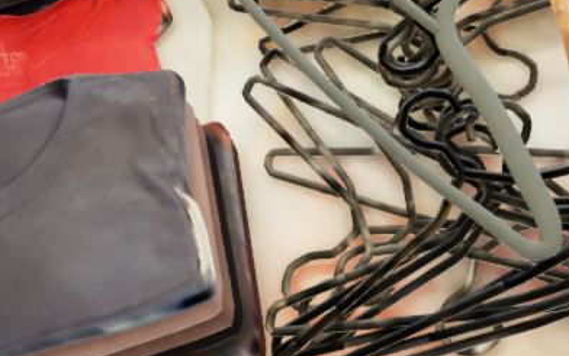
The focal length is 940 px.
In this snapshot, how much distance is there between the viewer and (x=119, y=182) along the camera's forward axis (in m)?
0.622

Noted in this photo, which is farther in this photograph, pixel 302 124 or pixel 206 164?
pixel 302 124

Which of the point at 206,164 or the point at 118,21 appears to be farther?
the point at 118,21

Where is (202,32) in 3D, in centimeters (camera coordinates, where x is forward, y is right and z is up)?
(82.9, -7.1, 12.6)

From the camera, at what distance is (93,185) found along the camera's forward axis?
2.053 ft

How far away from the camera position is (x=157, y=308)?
57.5cm

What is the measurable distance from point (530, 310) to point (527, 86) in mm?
207

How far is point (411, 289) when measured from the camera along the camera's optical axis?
639 millimetres

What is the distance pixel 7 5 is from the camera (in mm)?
892

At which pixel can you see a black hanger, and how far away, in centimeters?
[395,336], 60.1 centimeters

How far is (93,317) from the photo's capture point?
0.578 metres

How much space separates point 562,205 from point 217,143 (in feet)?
0.880

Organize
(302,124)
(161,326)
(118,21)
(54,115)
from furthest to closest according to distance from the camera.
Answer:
1. (118,21)
2. (302,124)
3. (54,115)
4. (161,326)

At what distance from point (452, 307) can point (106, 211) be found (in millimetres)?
230

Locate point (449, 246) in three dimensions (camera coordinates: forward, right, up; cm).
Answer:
(62.7, 11.1, -4.6)

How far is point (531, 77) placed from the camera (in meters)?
0.726

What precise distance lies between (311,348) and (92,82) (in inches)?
9.42

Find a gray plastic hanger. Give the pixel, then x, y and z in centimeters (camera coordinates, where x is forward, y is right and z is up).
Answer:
(486,95), at (64.8, 14.1, 5.8)

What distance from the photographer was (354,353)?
602mm
